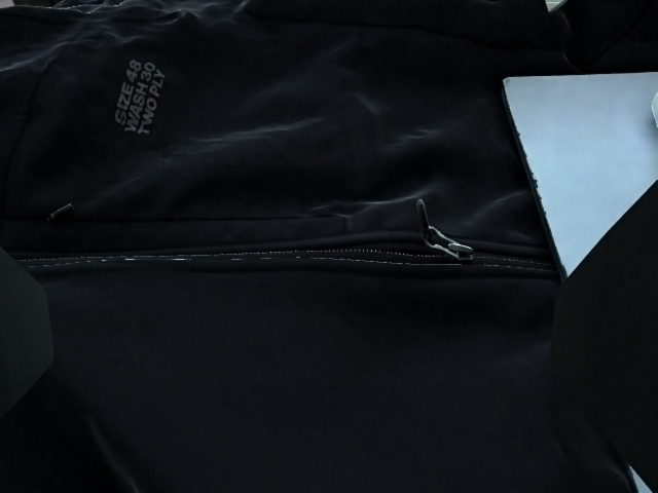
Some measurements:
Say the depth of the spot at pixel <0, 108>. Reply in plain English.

The spot at pixel <0, 108> sits about 339 mm away.

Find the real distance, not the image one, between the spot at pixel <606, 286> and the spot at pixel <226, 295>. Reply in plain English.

Roughly 241 mm in a straight line.

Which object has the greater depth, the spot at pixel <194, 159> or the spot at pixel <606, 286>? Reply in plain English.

The spot at pixel <194, 159> is further.

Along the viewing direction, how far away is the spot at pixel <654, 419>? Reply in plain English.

67 mm from the camera.

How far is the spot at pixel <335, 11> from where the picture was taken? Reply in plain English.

I'd say 400 mm.

